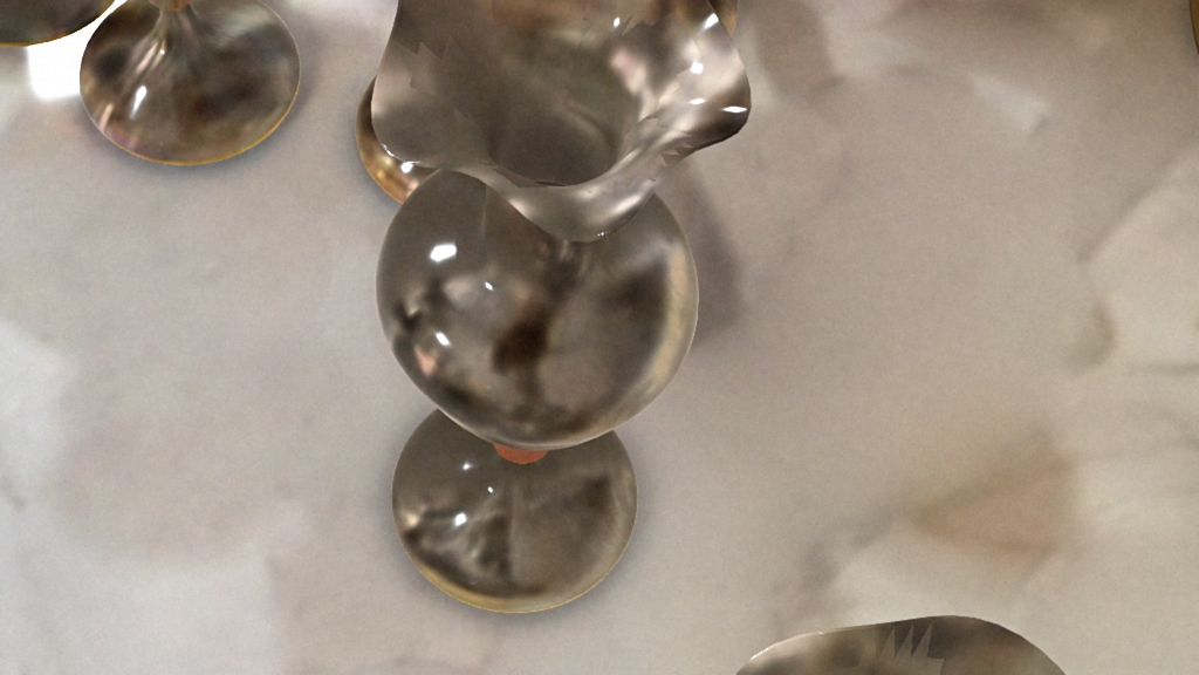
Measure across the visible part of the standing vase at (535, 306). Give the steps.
Physical size ≈ 8.4 cm
Opposite edges: (376, 306), (697, 306)
Size in the image = 697 − 376 = 321 px
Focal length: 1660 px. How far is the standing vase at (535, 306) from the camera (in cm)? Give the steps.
Depth = focal length × physical size / size in the image = 1660 × 8.4 / 321 = 43.4 cm
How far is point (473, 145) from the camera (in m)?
0.37
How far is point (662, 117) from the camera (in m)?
0.37
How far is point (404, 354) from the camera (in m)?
0.43
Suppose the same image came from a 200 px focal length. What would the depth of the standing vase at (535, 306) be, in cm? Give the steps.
Depth = focal length × physical size / size in the image = 200 × 8.4 / 321 = 5.2 cm
